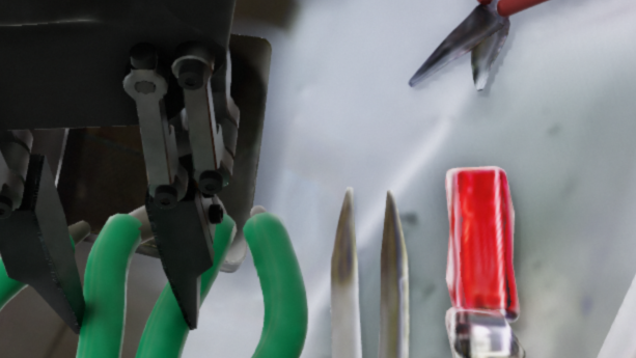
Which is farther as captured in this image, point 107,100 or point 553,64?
point 553,64

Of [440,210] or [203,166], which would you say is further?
[440,210]

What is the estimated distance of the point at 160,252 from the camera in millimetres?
900

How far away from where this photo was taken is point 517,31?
4.064ft

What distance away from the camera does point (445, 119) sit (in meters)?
1.23

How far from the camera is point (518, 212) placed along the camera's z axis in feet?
3.99

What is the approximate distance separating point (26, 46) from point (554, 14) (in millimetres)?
428

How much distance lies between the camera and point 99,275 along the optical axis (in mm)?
949

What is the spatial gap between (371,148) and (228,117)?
0.34 meters

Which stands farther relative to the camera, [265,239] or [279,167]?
[279,167]

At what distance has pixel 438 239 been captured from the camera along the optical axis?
121.2 centimetres

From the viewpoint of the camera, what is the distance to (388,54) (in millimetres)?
1233

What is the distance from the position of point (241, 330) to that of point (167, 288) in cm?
25.7

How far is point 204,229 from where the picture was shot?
895 millimetres

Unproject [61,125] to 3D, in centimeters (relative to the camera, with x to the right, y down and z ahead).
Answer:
(-6.4, -1.3, 86.4)

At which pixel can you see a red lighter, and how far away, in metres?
[489, 212], 1.208 metres

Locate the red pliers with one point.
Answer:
[493,34]

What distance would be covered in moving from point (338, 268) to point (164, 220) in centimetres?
31.6

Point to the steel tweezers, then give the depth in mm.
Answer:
(347,271), 1202 mm

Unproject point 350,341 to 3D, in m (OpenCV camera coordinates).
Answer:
(0.011, 0.056, 1.193)
